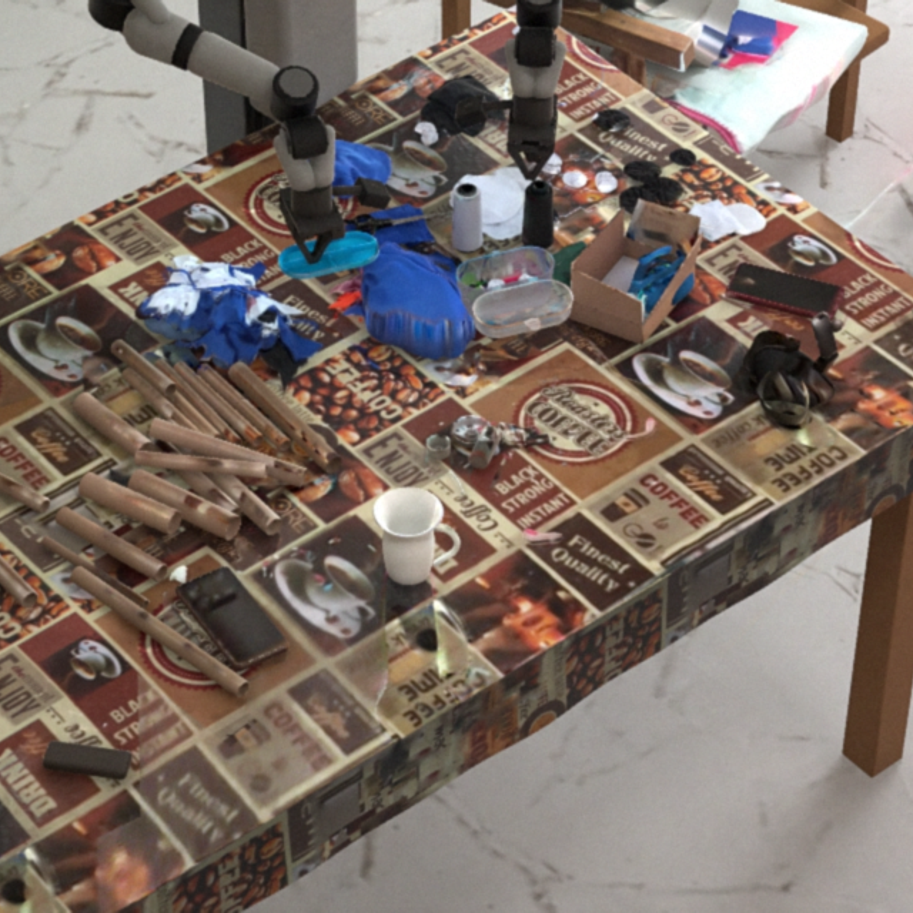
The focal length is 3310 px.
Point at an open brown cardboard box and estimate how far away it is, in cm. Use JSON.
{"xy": [621, 317], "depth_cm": 470.6}
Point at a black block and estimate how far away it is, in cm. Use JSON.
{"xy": [56, 761], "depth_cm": 415.5}
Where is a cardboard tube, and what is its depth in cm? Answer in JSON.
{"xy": [111, 601], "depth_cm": 435.1}
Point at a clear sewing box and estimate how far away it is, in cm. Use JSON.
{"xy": [529, 297], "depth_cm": 474.9}
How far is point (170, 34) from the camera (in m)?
4.498
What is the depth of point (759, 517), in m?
4.466
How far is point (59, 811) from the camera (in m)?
4.120
